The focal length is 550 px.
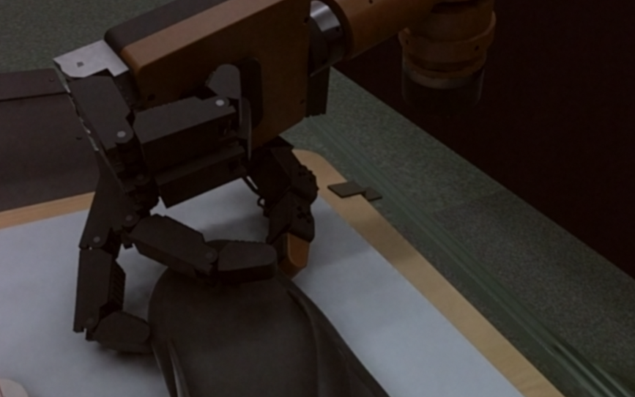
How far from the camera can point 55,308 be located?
1.219 ft

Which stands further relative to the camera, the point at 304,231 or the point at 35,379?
the point at 304,231

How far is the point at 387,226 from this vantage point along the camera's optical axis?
0.499 metres

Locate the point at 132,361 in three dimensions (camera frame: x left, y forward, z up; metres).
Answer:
(0.112, 0.341, -0.100)

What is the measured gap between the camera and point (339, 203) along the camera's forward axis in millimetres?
523

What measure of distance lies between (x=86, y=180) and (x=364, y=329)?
0.655m

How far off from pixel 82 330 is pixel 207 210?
0.163m

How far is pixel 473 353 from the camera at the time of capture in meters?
0.362

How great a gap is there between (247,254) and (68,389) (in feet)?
0.425

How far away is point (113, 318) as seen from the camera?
0.327m

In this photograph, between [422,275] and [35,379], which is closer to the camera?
[35,379]

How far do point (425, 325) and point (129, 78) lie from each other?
0.804 ft

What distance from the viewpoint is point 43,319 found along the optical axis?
0.363m

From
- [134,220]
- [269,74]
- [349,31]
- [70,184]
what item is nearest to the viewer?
[134,220]

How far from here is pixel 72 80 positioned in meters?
0.302

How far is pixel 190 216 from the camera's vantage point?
0.460 metres

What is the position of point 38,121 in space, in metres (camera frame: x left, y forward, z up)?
(0.486, 1.017, 0.132)

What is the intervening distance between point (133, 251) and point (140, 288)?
41 millimetres

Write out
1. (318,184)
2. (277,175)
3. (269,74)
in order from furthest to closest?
(318,184) → (277,175) → (269,74)

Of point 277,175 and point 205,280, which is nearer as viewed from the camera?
point 205,280

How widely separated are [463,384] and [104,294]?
0.747ft

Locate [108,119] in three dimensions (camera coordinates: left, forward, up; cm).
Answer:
(10.3, 28.6, 3.9)

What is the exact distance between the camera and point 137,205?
0.317 metres
